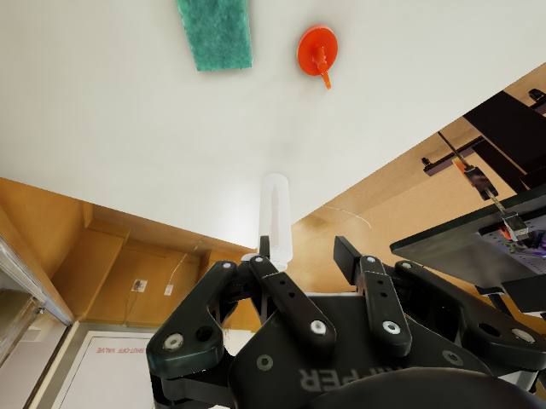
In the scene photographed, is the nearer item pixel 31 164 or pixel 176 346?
pixel 176 346

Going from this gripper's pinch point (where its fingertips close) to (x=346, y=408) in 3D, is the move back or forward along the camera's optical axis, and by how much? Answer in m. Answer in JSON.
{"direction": "back", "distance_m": 0.136}

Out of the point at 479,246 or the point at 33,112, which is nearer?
the point at 33,112

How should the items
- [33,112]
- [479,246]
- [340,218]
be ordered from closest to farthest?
[33,112] < [479,246] < [340,218]

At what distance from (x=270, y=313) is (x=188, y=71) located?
26.7cm

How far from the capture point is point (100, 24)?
0.196 metres

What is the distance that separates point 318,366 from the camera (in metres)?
0.061

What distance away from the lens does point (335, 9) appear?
0.188 meters

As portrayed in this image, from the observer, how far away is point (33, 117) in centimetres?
27.4

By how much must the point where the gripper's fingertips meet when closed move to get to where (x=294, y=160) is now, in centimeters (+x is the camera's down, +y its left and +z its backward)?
(-11.0, -1.4, -16.7)

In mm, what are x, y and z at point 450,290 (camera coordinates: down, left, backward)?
(41, -84, -93)

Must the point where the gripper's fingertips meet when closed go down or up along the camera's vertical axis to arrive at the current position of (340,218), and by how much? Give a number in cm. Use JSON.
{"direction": "down", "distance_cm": 10.2}

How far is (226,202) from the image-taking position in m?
0.431

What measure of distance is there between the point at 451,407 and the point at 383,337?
0.124 feet

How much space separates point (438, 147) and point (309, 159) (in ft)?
4.456

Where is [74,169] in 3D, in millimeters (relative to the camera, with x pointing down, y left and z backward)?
(-63, 360, -354)

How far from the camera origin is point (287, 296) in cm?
8.2

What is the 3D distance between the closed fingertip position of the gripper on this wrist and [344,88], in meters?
0.205

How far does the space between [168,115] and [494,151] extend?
4.869ft

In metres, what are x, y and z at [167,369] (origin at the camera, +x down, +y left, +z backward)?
(0.051, 0.033, -0.060)

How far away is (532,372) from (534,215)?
43.5cm

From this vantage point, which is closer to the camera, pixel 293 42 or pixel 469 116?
pixel 293 42

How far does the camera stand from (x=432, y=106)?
0.861 feet

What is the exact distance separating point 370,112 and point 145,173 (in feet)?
1.272

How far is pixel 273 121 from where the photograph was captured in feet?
0.915

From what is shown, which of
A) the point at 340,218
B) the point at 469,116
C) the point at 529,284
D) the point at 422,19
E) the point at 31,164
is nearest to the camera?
the point at 422,19

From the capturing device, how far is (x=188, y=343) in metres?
0.064
